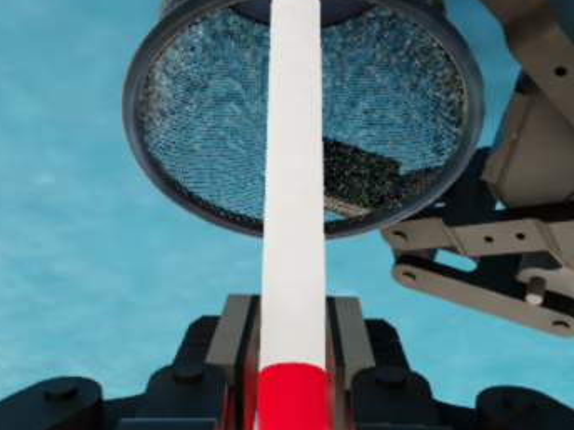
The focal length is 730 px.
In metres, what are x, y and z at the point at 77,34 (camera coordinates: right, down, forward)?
(-0.081, -0.070, 0.279)

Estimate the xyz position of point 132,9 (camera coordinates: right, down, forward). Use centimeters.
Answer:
(-5.8, -7.7, 27.0)

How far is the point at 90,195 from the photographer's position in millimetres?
353

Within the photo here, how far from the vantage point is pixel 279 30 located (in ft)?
0.656

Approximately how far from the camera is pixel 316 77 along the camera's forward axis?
19.2cm

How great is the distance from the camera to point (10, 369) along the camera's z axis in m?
0.491

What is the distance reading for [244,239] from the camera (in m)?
0.379

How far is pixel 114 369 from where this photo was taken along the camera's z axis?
1.608ft

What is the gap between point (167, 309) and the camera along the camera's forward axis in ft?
1.416

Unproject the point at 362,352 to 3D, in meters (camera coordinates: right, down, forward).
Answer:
(0.013, 0.023, 0.126)

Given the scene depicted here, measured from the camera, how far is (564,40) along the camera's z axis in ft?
0.490

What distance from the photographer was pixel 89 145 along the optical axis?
1.070ft

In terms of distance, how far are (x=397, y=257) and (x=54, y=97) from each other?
6.36 inches
